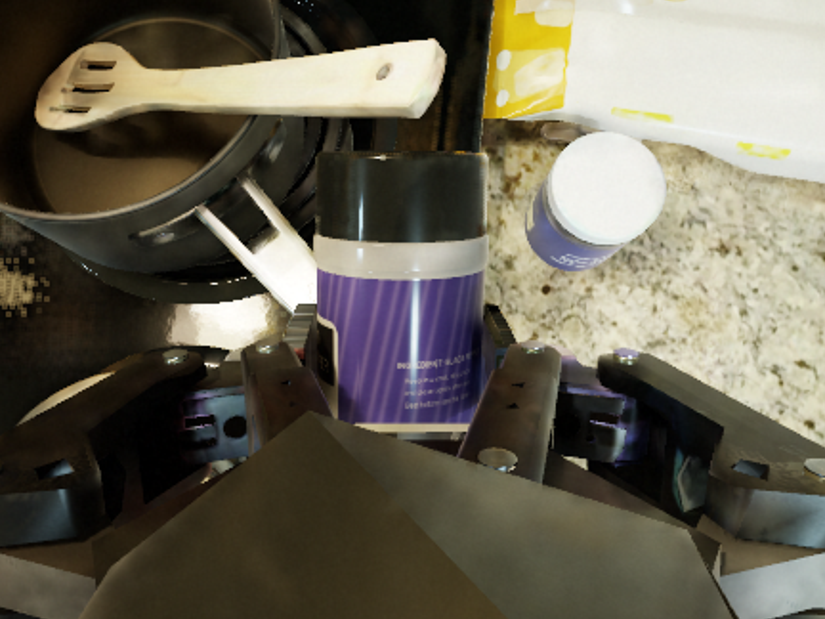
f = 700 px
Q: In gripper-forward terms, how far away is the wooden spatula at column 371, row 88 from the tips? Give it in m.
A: 0.062 m
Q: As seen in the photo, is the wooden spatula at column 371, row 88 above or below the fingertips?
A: above
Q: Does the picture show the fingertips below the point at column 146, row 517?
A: no
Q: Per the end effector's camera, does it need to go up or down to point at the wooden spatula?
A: up
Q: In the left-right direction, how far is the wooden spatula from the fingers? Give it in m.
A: 0.009 m left
